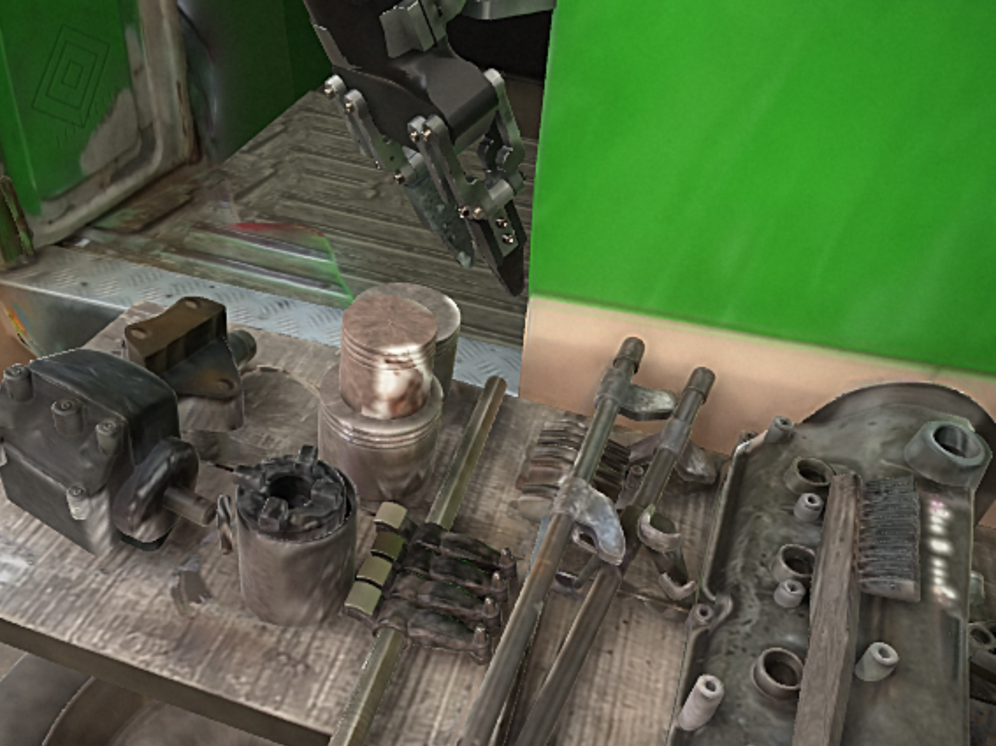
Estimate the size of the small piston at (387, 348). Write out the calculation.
Actual span ≈ 7.4 cm
Edge pixels: (385, 419), (390, 297)
Span in the image = √((390 − 385)² + (419 − 297)²) = 122 px
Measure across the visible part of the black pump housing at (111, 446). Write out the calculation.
Actual span ≈ 13.8 cm
Edge pixels: (3, 490), (242, 394)
Span in the image = √((242 − 3)² + (490 − 394)²) = 258 px
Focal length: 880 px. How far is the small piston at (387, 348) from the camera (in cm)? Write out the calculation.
Distance from the camera = focal length × actual span / span in the image = 880 × 7.4 / 122 = 53.4 cm
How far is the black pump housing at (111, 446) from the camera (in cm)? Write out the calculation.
Distance from the camera = focal length × actual span / span in the image = 880 × 13.8 / 258 = 47.1 cm
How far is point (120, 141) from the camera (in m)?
1.029
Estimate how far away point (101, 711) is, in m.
0.863
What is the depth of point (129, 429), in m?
0.443
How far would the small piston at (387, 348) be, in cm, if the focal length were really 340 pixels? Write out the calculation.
Distance from the camera = focal length × actual span / span in the image = 340 × 7.4 / 122 = 20.6 cm
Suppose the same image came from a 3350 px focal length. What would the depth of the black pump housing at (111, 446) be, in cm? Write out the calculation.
Distance from the camera = focal length × actual span / span in the image = 3350 × 13.8 / 258 = 179.2 cm
